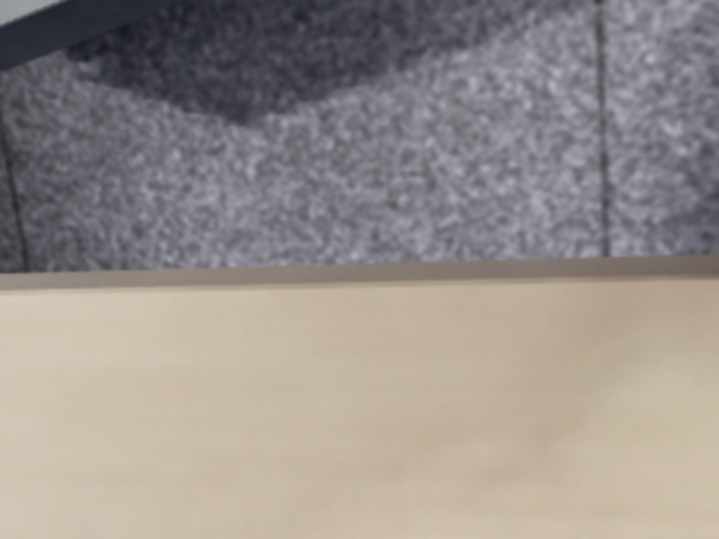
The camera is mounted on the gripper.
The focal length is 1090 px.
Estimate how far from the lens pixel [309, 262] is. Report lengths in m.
1.070
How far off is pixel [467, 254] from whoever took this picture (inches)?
40.4
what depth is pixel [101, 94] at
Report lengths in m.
1.082
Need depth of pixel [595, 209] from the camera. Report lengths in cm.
98.5
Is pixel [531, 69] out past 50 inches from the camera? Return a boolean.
false
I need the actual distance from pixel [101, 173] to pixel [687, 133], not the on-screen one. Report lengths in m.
0.569
